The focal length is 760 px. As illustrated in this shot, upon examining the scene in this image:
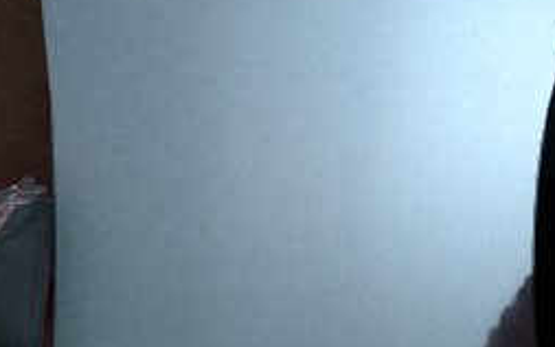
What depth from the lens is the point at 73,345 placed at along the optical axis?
10.0 cm

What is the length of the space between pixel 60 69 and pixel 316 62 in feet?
0.12

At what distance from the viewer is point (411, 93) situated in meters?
0.11

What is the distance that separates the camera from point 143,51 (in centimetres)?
10.6

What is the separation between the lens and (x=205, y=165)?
4.10 inches

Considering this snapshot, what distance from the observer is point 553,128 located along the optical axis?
6.50 inches

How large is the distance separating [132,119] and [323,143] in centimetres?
2.7

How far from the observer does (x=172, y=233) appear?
10.3 cm

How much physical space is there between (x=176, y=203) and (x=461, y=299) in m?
0.04

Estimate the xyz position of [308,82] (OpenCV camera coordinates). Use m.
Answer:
(0.004, -0.013, 0.107)

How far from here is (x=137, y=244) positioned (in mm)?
102

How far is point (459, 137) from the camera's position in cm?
10.7

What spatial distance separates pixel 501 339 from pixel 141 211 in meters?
0.05

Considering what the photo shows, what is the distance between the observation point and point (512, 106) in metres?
0.11

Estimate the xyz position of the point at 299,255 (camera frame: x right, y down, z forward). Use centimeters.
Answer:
(0.3, 1.1, 10.3)

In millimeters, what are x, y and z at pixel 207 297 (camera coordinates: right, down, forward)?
(-10, 17, 102)

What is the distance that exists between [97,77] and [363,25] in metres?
0.04

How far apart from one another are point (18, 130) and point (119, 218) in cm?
7.1
